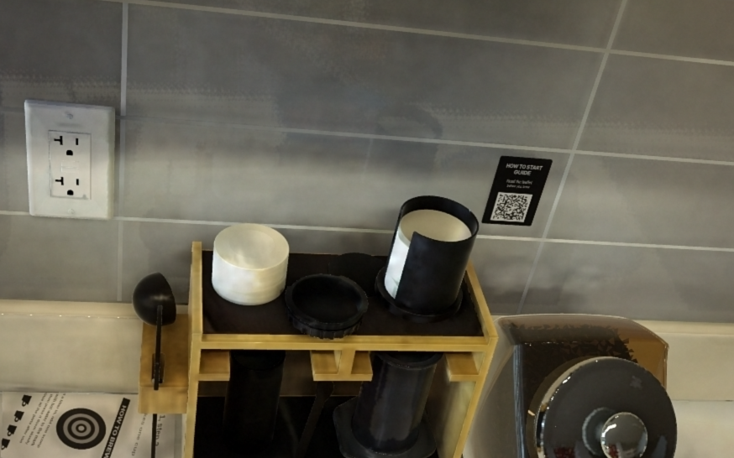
Prompt: what depth is the black lid at pixel (x=331, y=304) at
Response: That's 79.6 centimetres.

Prompt: What is the direct line distance between the black canister at pixel (x=416, y=268) and the black lid at pixel (x=331, y=304)?
Response: It's about 8.1 centimetres.

Prompt: If I'm looking through this camera, how far away is the small white container at pixel (x=254, y=277)?
Response: About 76.3 centimetres from the camera.

